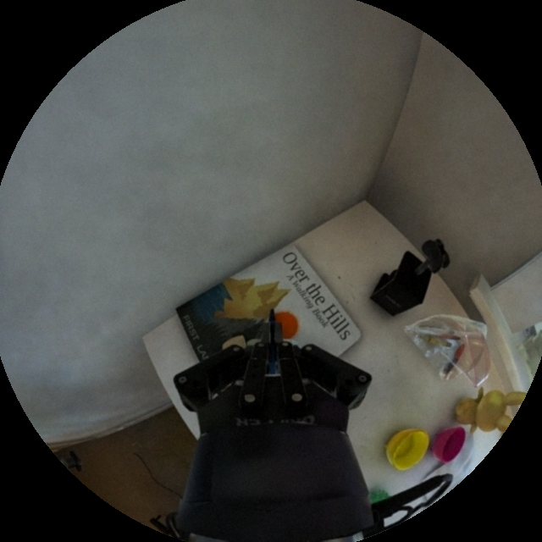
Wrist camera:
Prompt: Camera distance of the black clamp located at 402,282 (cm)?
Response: 18.5 cm.

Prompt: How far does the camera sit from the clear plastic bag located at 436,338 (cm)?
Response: 19.5 cm.

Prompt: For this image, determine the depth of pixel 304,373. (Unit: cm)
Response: 13.6 cm.

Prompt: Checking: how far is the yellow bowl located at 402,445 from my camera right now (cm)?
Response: 14.4 cm.

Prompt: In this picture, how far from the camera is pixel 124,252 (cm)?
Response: 12.5 cm.

